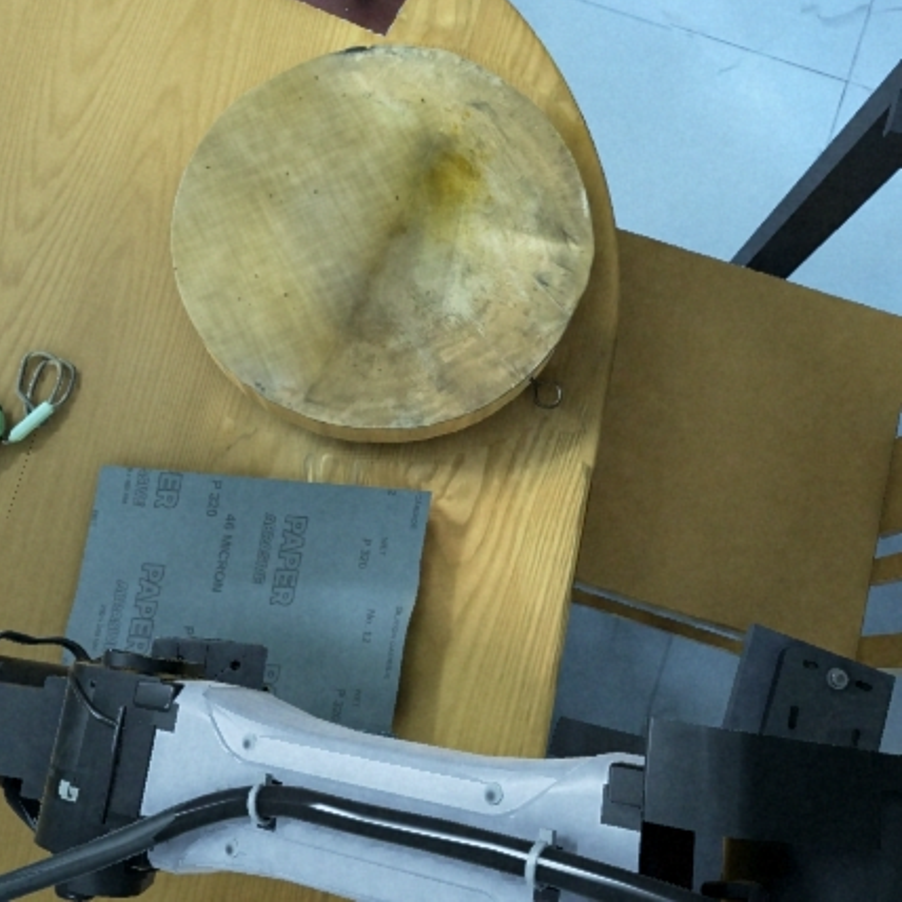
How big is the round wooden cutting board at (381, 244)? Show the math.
True size ≈ 30.2 cm
Opposite edges: (179, 292), (585, 196)
Apparent size = √((585 − 179)² + (292 − 196)²) = 417 px
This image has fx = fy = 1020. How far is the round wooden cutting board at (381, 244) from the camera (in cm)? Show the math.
Depth = focal length × true size ÷ apparent size = 1020 × 30.2 ÷ 417 = 73.9 cm
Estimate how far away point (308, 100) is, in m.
0.77
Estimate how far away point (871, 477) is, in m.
1.06
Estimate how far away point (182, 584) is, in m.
0.70
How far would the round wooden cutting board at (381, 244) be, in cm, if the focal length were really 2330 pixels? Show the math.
Depth = focal length × true size ÷ apparent size = 2330 × 30.2 ÷ 417 = 168.7 cm
